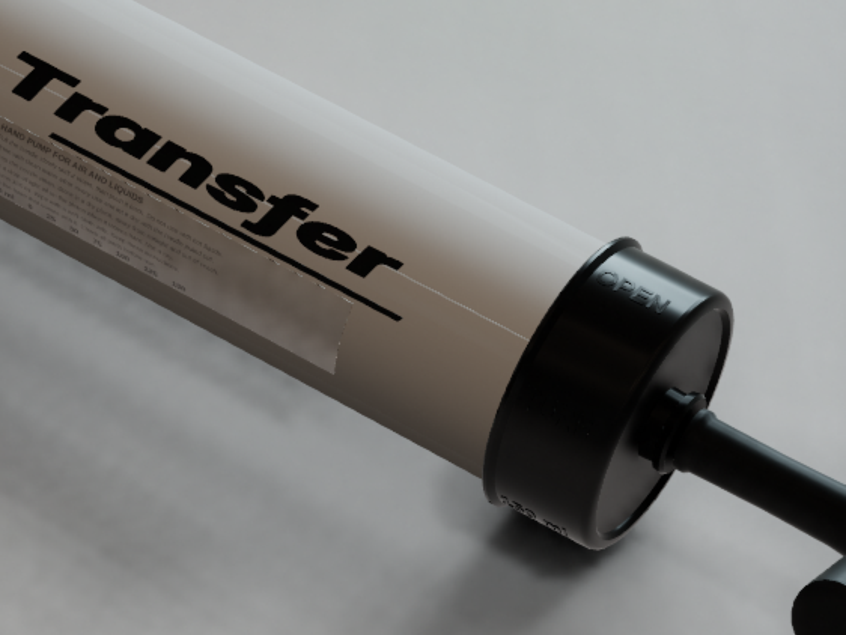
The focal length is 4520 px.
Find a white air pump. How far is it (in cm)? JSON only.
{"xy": [374, 267], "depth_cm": 58.0}
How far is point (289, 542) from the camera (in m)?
0.584
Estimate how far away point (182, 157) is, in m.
0.591
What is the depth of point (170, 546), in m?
0.579
